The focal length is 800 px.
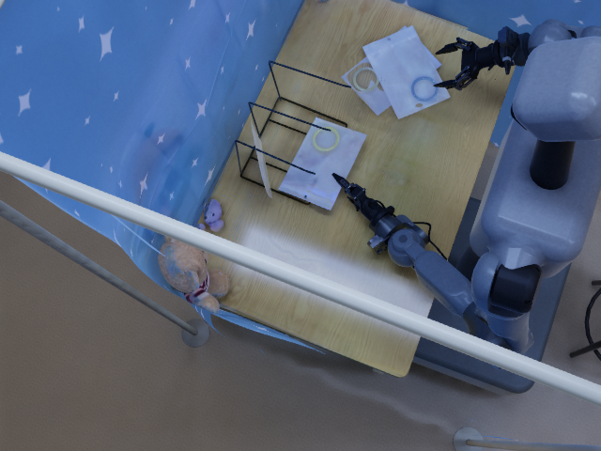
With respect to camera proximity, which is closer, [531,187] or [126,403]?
[531,187]

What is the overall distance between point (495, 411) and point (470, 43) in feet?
4.416

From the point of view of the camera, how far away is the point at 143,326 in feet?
9.432

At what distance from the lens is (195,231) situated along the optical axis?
919 millimetres

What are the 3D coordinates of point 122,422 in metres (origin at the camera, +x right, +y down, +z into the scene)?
(-0.625, 0.690, 2.793)

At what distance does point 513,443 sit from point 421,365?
0.886 meters

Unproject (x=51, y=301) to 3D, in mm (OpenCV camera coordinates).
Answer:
(-915, 277, 2921)

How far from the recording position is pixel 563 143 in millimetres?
1356

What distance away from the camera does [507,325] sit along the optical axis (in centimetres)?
161.9

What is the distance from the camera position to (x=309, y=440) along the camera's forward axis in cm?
273.8

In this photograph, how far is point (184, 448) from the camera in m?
2.757

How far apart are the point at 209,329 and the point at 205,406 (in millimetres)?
270

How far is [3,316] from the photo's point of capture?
2918mm

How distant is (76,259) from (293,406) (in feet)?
4.453

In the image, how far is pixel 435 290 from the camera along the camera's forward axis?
1.925 meters

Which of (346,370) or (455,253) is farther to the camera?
(346,370)
